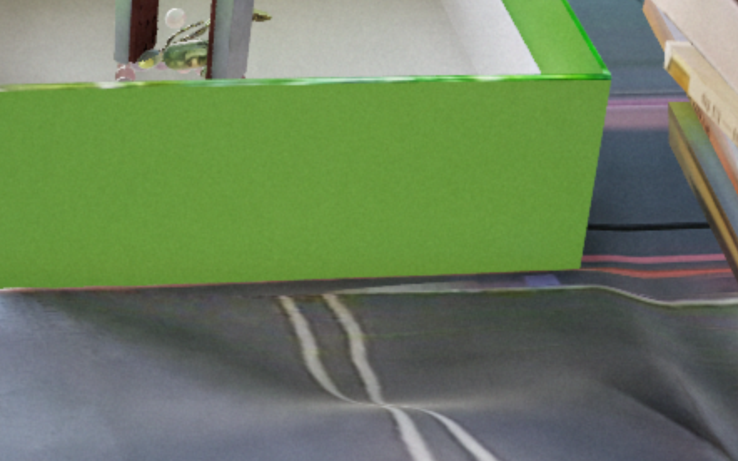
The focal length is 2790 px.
Along the camera's viewing axis, the surface at (127, 25) is 95.2 cm out.
Along the camera's viewing axis, the green stone jewellery located at (184, 52) is 94.9 cm out.
Along the camera's viewing axis, the surface at (131, 126) is 88.2 cm out.
